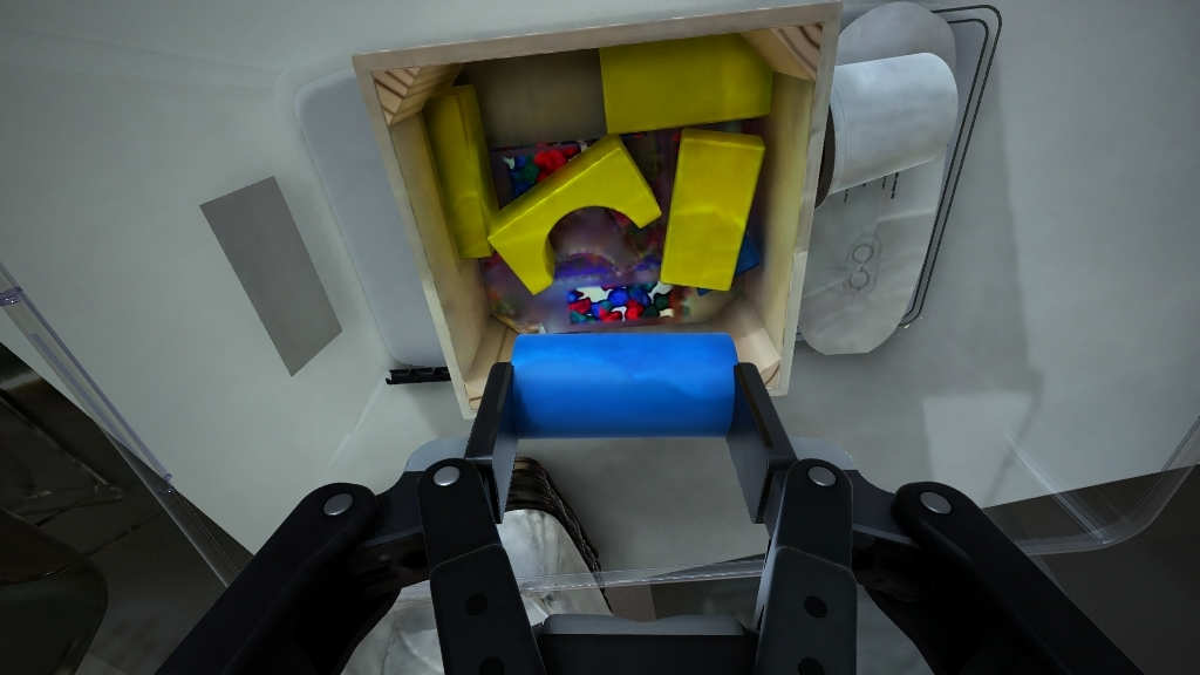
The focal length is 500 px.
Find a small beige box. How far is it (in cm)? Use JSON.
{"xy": [552, 94], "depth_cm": 19.7}
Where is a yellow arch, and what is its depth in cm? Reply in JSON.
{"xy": [601, 176], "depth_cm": 17.7}
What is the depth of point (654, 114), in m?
0.180
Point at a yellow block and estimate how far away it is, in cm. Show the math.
Position in the image: (727, 186)
Endpoints: (700, 288), (724, 132)
Span in pixels = sqrt((724 - 700)**2 + (288 - 132)**2) = 158 px
True span ~ 6.1 cm
Distance = focal length * true span / span in pixels = 500 * 6.1 / 158 = 19.3 cm
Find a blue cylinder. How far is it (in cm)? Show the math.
Position in the image: (624, 399)
Endpoints: (513, 386), (734, 386)
Span in pixels = 734 - 513 = 221 px
True span ~ 5.7 cm
Distance = focal length * true span / span in pixels = 500 * 5.7 / 221 = 12.9 cm
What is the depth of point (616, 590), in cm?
166.9
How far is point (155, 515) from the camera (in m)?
1.041
